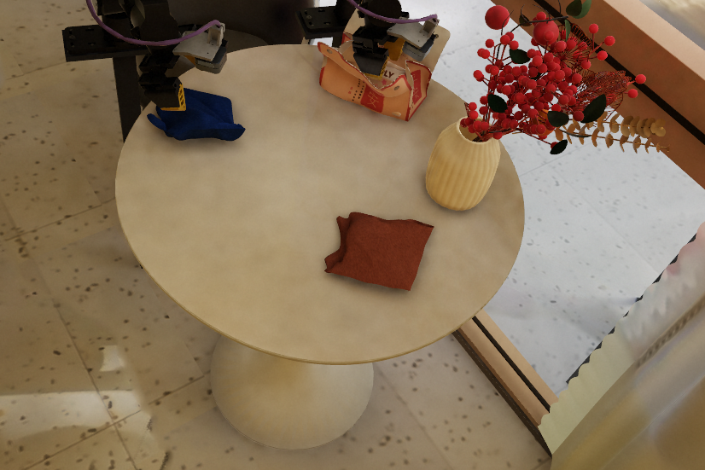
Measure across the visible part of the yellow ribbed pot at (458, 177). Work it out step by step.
True size ≈ 11.0 cm
Edges: (431, 151), (493, 178)
Size in pixels = √((493 - 431)² + (178 - 151)²) = 68 px
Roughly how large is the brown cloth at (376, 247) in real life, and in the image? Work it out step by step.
True size ≈ 13.2 cm
Edges: (340, 238), (421, 259)
Size in pixels = √((421 - 340)² + (259 - 238)²) = 84 px
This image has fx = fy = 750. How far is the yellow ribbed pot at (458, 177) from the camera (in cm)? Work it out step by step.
Depth = focal length × true size / size in pixels = 750 × 11.0 / 68 = 121.3 cm
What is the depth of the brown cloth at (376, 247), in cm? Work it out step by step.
Depth = focal length × true size / size in pixels = 750 × 13.2 / 84 = 117.9 cm
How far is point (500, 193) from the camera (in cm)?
133.2
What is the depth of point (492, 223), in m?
1.284
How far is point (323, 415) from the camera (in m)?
1.769
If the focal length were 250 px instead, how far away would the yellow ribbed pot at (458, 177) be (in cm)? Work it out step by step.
Depth = focal length × true size / size in pixels = 250 × 11.0 / 68 = 40.4 cm
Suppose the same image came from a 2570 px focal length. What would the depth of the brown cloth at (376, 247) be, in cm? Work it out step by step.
Depth = focal length × true size / size in pixels = 2570 × 13.2 / 84 = 403.9 cm
